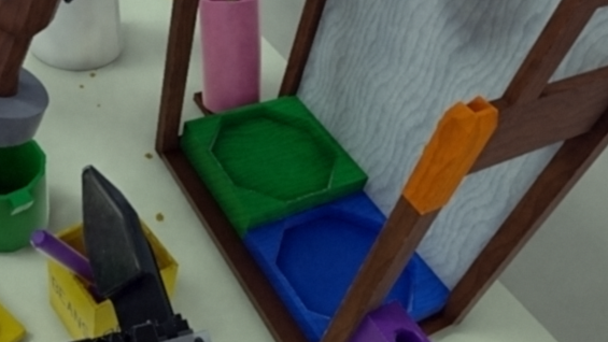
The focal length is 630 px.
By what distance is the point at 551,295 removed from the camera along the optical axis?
1.588ft

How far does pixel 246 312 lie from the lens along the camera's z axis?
0.404 metres

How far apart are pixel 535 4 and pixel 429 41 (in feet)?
0.232

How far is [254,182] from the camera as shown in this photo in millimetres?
453

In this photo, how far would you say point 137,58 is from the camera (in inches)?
21.72

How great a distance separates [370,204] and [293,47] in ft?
0.436

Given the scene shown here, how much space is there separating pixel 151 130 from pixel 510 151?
29.7 centimetres

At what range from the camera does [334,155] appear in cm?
48.4

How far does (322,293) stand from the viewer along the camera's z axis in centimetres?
42.0

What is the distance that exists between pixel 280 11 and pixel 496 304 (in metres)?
0.363

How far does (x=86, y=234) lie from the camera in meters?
0.250

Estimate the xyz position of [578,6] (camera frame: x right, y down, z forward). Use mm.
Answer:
(87, -54, 221)

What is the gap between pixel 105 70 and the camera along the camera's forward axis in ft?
1.739

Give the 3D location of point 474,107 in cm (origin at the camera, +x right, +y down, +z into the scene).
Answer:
(5.9, -2.3, 23.7)

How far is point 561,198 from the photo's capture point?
0.351m

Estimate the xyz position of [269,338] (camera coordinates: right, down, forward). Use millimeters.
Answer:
(-24, 104, 396)
